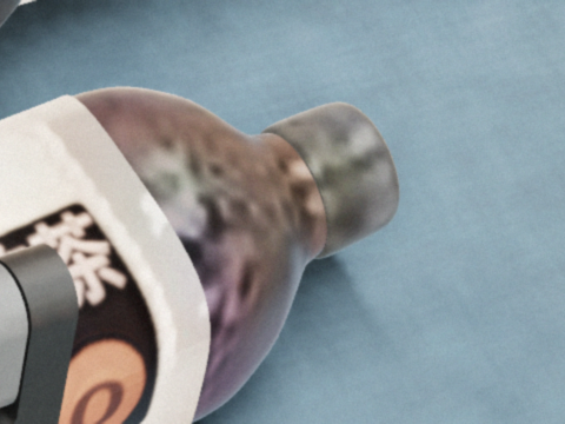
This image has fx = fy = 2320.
[request] What's the 3D distance point 199,94 to point 120,7, in cm?
[reply] 2.9 cm
[request] Need the farther of point 197,273 and point 120,7 from the camera.
[reply] point 120,7
[request] Report the depth value at point 151,147. Use cm.
[reply] 42.3 cm
[request] So how far away from us is point 447,393 in this picture, in cm?
[reply] 47.0 cm
[request] What's the distance to point 199,94 from the camera position, in cm?
[reply] 50.6 cm
